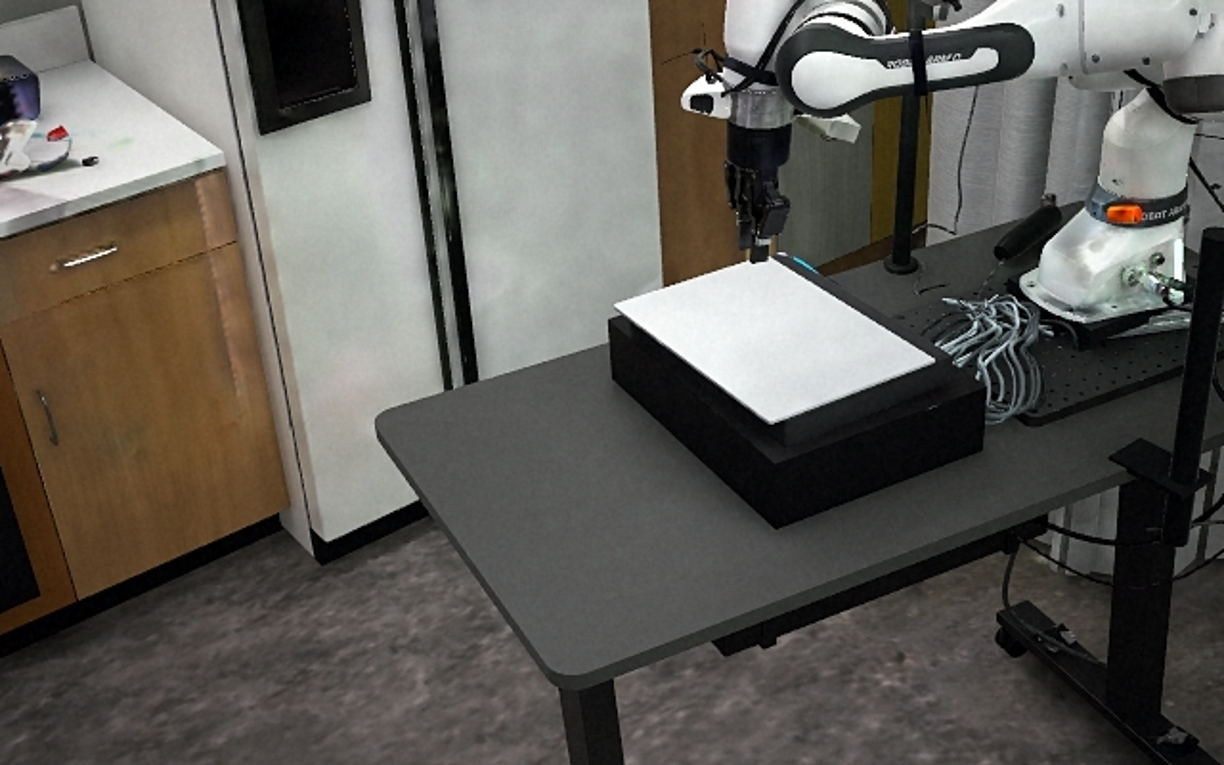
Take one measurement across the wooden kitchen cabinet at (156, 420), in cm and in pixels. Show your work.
Actual size ≈ 44.8 cm
Endpoints: (34, 457), (267, 387)
Size in the image = sqrt((267 - 34)^2 + (457 - 387)^2) = 243 px
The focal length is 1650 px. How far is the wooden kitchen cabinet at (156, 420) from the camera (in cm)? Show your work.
Distance from the camera = focal length * actual size / size in the image = 1650 * 44.8 / 243 = 304.2 cm
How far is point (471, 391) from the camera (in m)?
2.202
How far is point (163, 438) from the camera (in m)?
3.076
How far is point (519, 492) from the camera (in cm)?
199.5
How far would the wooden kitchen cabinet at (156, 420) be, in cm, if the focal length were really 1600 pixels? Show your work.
Distance from the camera = focal length * actual size / size in the image = 1600 * 44.8 / 243 = 295.0 cm
